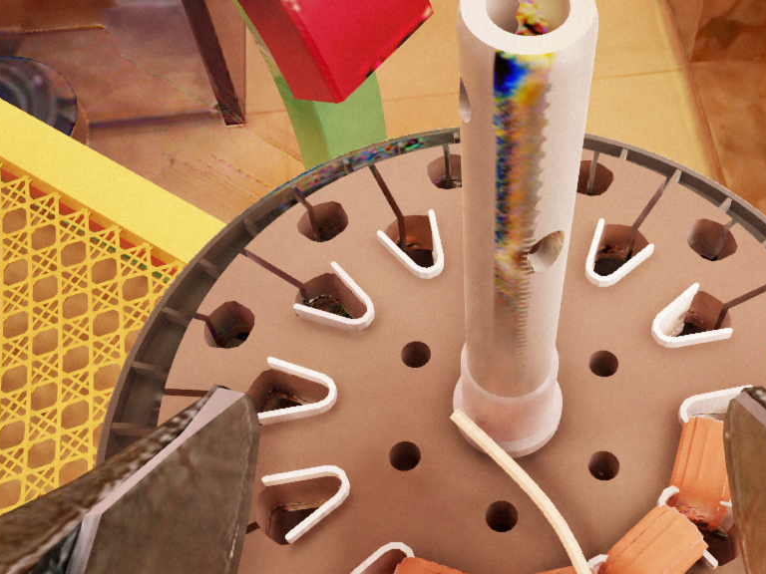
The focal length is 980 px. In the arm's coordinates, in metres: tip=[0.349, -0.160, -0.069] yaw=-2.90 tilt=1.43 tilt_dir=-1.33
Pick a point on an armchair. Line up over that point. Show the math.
Armchair: at (69, 171)
Where the gripper would land: (485, 442)
Offset right in the image ≈ -0.183 m
Offset up in the image ≈ 0.204 m
Image right, in the arm's axes = (cos(yaw), sin(yaw)) = (cos(-2.90), sin(-2.90)) = (-0.971, -0.239)
Image up, in the arm's axes = (-sin(yaw), cos(yaw)) = (0.239, -0.971)
Move = offset right × image right + offset up × image up = -0.183 × (-0.971, -0.239) + 0.204 × (0.239, -0.971) = (0.226, -0.154) m
Target = tip + move = (0.349, -0.160) + (0.226, -0.154) = (0.575, -0.314) m
Distance to move = √(0.226² + (-0.154)²) = 0.273 m
Already lined up (within 0.02 m)? 0.273 ≥ 0.02, so no
